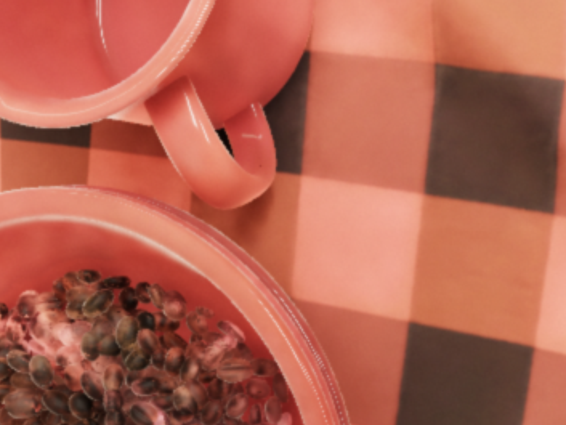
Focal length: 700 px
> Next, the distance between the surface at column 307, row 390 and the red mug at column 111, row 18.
6.1 inches.
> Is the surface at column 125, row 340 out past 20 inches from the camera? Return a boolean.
False
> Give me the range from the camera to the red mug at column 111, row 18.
9.9 inches.
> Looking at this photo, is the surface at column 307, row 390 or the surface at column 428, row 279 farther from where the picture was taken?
The surface at column 428, row 279.
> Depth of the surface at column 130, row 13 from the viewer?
9.8 inches.
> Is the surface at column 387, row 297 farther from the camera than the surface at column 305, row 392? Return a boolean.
True
